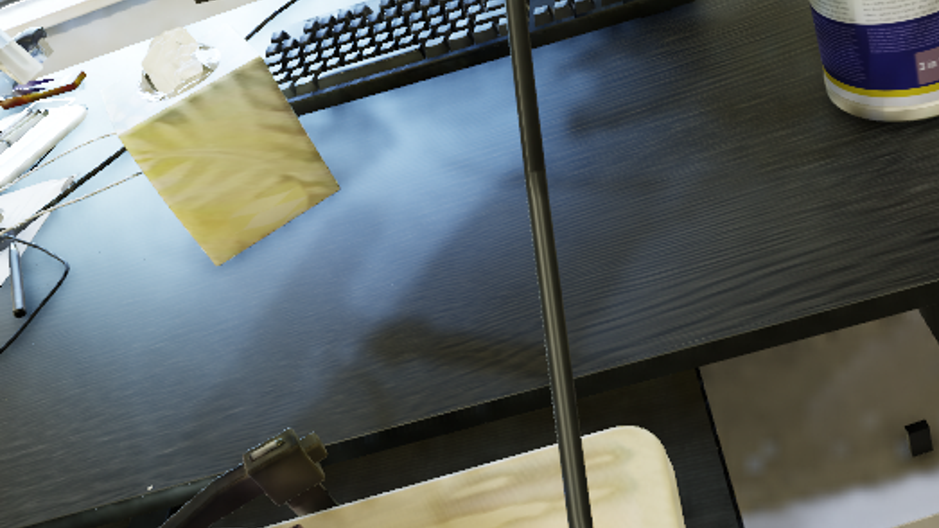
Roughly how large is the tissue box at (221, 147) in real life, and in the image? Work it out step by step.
Real size ≈ 18.0 cm
Opposite edges: (152, 38), (274, 231)
Size in the image = √((274 - 152)² + (231 - 38)²) = 228 px
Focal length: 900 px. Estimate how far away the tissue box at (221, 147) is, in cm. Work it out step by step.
Distance from the camera = focal length · real size / size in the image = 900 · 18.0 / 228 = 71.1 cm
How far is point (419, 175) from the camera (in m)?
0.708
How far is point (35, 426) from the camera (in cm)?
61.5
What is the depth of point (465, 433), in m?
1.468
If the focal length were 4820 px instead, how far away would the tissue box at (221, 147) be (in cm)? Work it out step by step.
Distance from the camera = focal length · real size / size in the image = 4820 · 18.0 / 228 = 380.5 cm
